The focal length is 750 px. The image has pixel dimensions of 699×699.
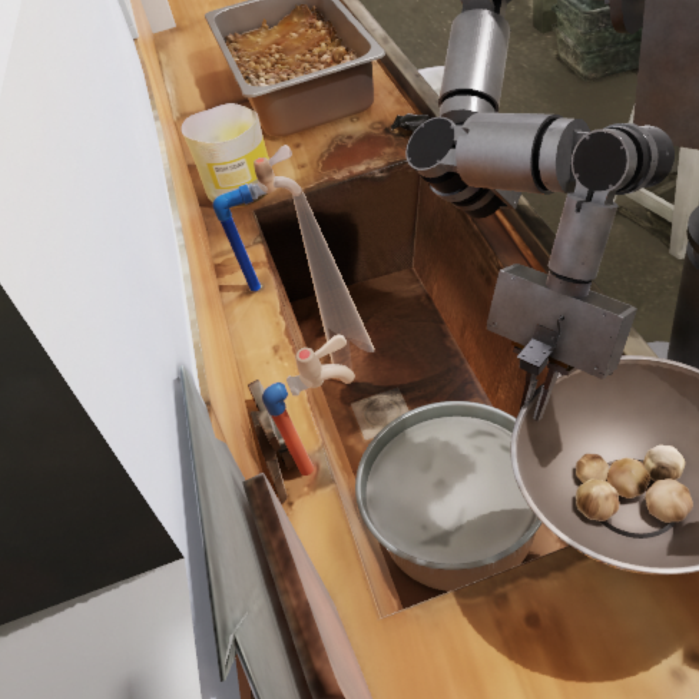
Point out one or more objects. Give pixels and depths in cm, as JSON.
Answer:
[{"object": "cutting boards", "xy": [311, 640], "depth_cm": 59.7}, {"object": "water pipe", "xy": [280, 393], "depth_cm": 93.3}, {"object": "large metal tray", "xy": [333, 86], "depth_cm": 166.4}]

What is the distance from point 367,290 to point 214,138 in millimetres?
459

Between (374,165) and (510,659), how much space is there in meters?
1.06

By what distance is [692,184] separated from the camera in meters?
2.26

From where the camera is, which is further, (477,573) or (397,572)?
(397,572)

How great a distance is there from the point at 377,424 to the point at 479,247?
381 millimetres

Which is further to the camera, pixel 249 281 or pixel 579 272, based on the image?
pixel 249 281

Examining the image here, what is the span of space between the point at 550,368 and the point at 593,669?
332 millimetres

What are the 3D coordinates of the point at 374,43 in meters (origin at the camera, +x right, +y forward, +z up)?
(0.057, 1.671, 0.687)

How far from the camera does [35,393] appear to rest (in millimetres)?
380

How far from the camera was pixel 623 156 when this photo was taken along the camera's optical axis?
0.72 meters

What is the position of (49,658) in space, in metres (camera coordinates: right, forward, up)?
(-0.186, 0.476, -0.192)

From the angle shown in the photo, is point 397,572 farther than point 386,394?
No

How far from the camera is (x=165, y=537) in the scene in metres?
0.49

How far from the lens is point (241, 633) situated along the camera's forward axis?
48.2cm

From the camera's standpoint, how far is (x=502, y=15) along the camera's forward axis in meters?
1.02

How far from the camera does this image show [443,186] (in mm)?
952

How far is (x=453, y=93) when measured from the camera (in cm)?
98.7
